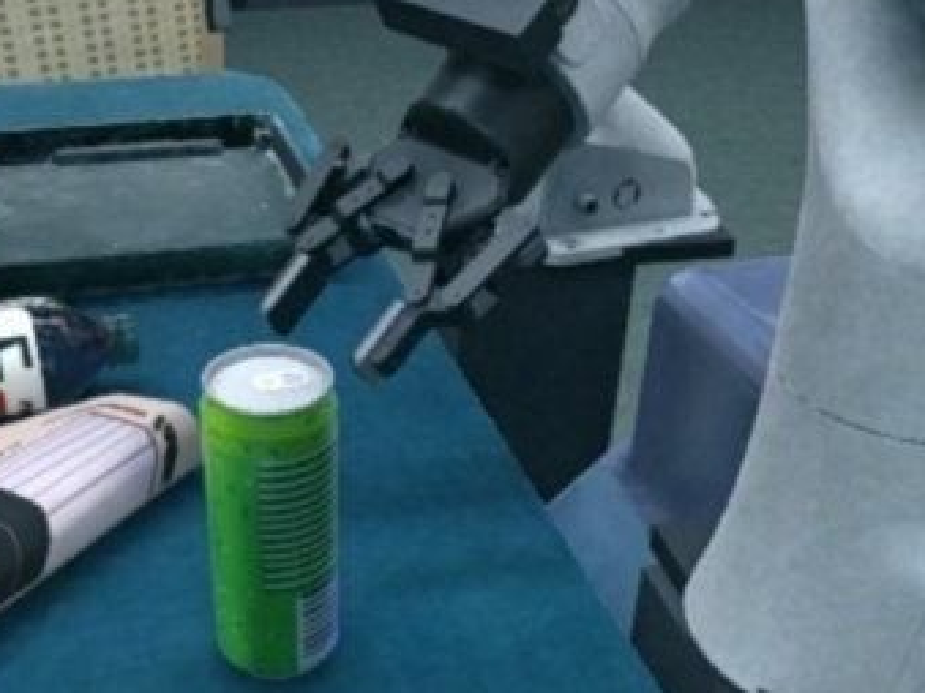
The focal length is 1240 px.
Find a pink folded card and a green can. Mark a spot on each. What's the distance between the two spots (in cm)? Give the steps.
Pink folded card: at (28, 519), depth ≈ 59.4 cm
Green can: at (252, 508), depth ≈ 50.9 cm
Difference in the image plane ≈ 11.7 cm
Depth difference = 59.4 - 50.9 = 8.5 cm
Total distance = √(difference in the image plane² + depth difference²) = √(11.7² + 8.5²) = 14.5 cm
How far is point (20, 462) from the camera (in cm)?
63.1
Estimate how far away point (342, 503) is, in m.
0.68
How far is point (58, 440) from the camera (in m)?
0.64
